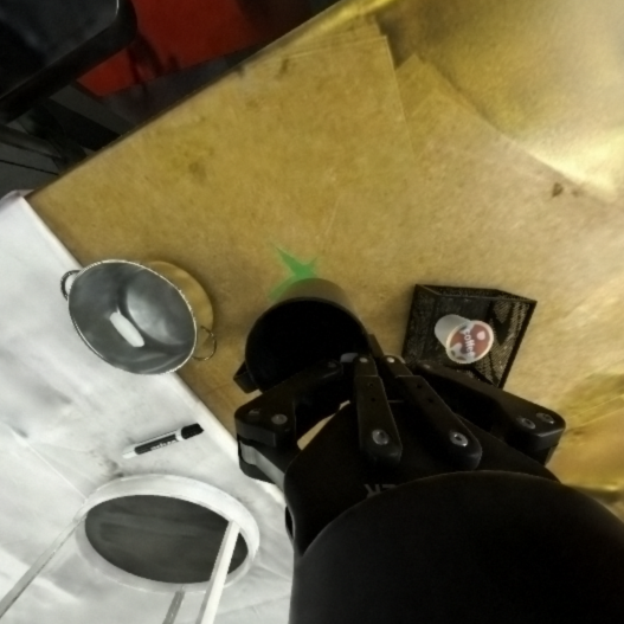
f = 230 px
how far away is the spot at pixel (x=53, y=120) from the camera in this shot
Use centimetres.
30.4

How far from the camera would you say the marker at (x=127, y=451) is, in centimetres?
34.2

Does the gap between the lens and the spot at pixel (x=415, y=399) exceed 4 cm?
yep

Can you see whether the small white cup at (x=473, y=339) or the silver bowl at (x=174, y=309) is farther from the camera?
silver bowl

Depth estimate for the spot at pixel (x=574, y=372), please. Use centimetres.
28.7

For the log: distance between the black mesh box at (x=502, y=333) and the marker at (x=127, y=451), in centimetres?
52.5

Please report the distance between the lens and the black mesh box at (x=502, y=333). Use centimetres.
24.5

The spot at pixel (x=399, y=193) — depth, in centimetres?
24.3

